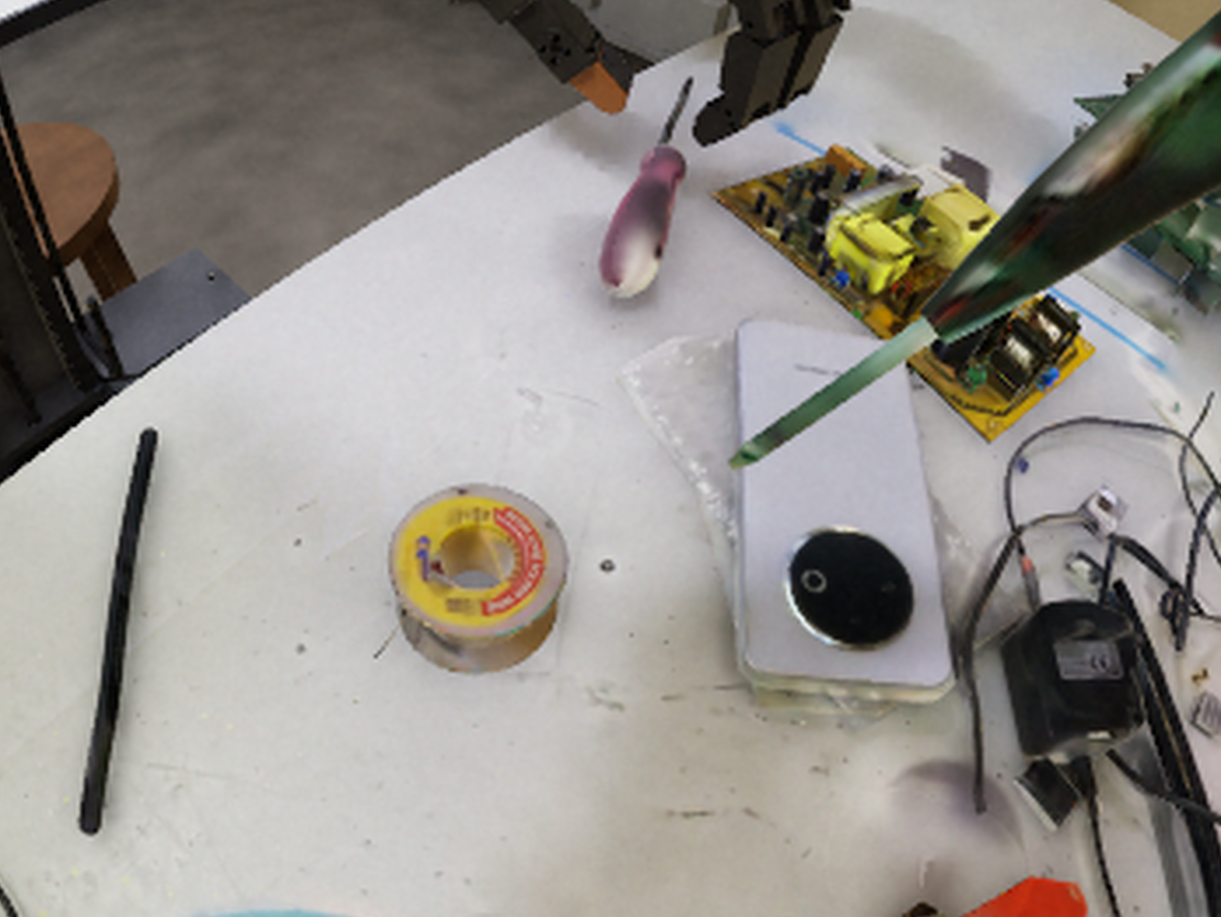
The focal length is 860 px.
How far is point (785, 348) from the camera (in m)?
0.368
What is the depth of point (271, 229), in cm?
152.4
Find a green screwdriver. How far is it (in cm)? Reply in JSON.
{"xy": [1177, 138], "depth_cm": 8.1}
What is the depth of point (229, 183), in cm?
159.9
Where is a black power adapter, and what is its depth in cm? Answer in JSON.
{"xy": [1089, 708], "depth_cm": 25.6}
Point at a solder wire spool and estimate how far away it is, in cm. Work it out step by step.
Location: (512, 537)
Edge pixels: (455, 671), (492, 486)
Span in the image = sqrt((492 - 455)^2 + (671 - 486)^2) = 189 px
True span: about 6.3 cm
Depth = focal length * true span / span in the image = 860 * 6.3 / 189 = 28.7 cm
